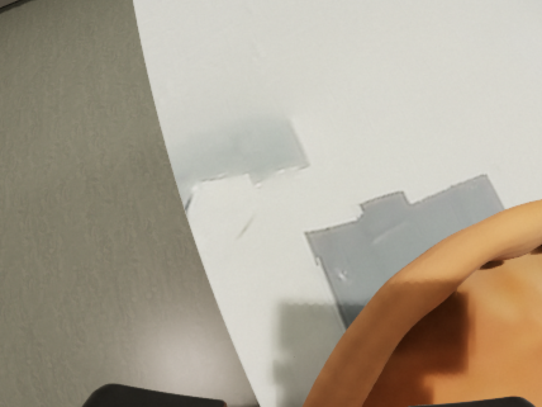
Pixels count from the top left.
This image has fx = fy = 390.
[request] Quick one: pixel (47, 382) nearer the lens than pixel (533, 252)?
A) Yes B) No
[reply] B) No
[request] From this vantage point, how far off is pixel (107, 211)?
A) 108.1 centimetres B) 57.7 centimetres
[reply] A) 108.1 centimetres
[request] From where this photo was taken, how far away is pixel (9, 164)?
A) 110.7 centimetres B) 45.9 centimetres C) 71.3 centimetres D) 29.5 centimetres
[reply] A) 110.7 centimetres
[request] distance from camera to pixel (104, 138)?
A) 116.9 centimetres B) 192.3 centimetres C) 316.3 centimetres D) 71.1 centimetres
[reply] A) 116.9 centimetres
